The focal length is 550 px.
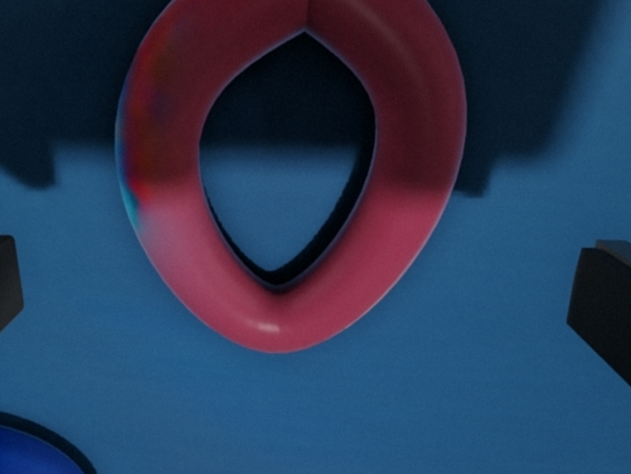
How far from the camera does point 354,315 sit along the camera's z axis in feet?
0.384

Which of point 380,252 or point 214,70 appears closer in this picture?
point 214,70

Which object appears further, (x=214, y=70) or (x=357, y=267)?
(x=357, y=267)

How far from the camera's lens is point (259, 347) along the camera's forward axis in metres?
0.122

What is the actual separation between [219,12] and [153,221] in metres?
0.040

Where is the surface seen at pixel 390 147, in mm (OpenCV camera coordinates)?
(13, -16, 98)

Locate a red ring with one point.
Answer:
(415, 97)

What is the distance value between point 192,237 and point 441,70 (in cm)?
5.4

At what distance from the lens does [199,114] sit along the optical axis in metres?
0.093

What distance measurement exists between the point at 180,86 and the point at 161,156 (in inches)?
0.53

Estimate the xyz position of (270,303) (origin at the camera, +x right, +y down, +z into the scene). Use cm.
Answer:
(-1.0, 1.5, 12.0)

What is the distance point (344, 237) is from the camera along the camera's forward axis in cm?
11.2

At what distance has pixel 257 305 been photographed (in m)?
0.118

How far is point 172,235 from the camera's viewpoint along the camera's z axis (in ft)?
0.339

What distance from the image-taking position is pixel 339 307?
0.115 m

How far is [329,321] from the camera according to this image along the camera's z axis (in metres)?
0.117

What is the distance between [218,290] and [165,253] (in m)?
0.014
